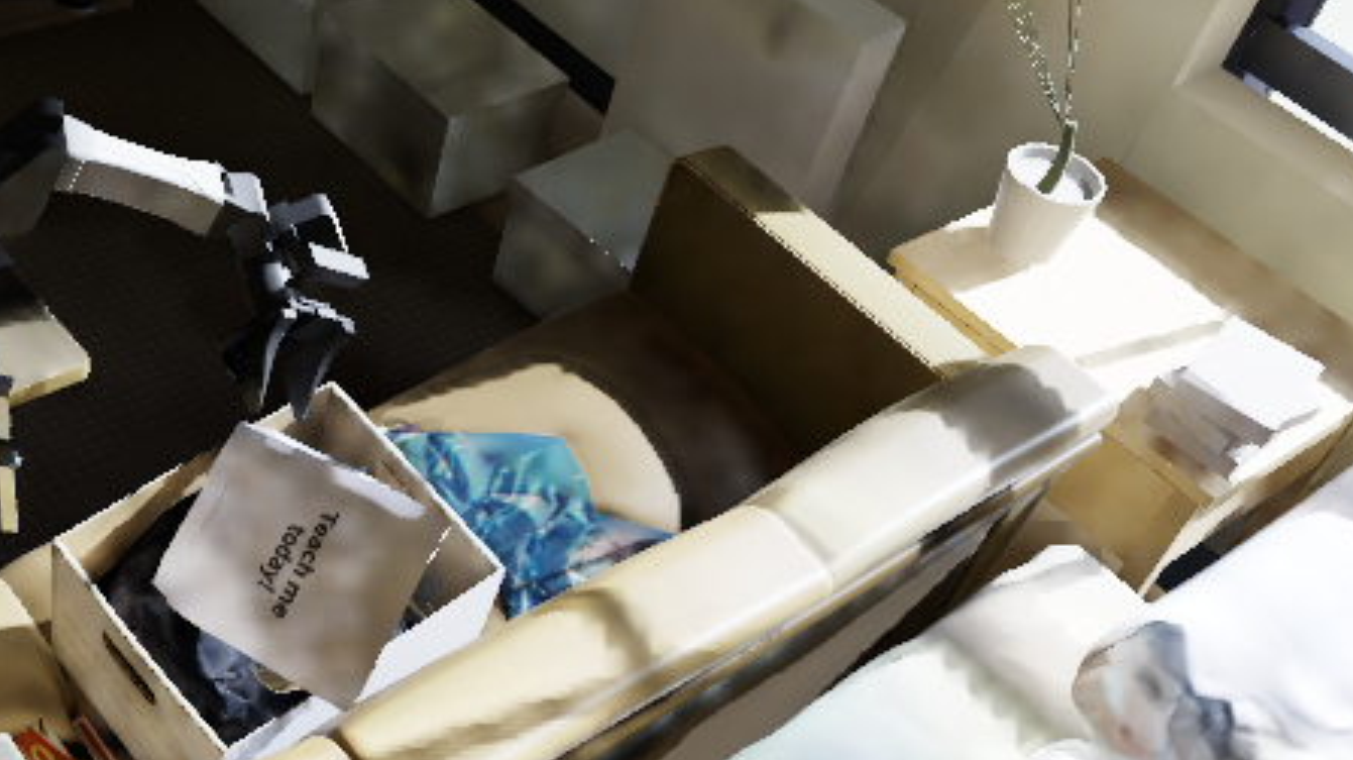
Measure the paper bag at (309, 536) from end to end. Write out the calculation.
Actual size: about 22.7 cm
Opposite edges: (247, 653), (347, 466)
Size in the image = sqrt((347 - 247)^2 + (653 - 466)^2) = 212 px
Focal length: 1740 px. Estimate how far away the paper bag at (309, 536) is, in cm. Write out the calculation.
Depth = focal length * actual size / size in the image = 1740 * 22.7 / 212 = 186.3 cm
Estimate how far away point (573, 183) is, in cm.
326.2
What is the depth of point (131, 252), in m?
3.285
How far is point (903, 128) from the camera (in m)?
3.255
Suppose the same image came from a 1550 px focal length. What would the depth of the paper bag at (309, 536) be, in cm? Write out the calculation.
Depth = focal length * actual size / size in the image = 1550 * 22.7 / 212 = 166.0 cm
